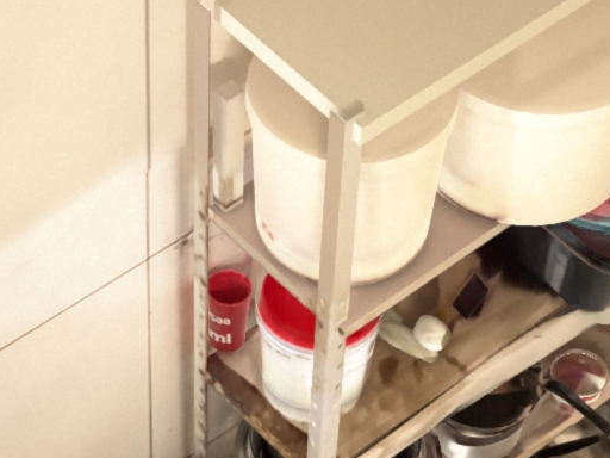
* **point (391,336) observed depth (meters):** 3.7
* **measured depth of point (596,63) (meters):** 3.3
* **direct distance point (281,301)–point (596,63) (meters):** 0.6
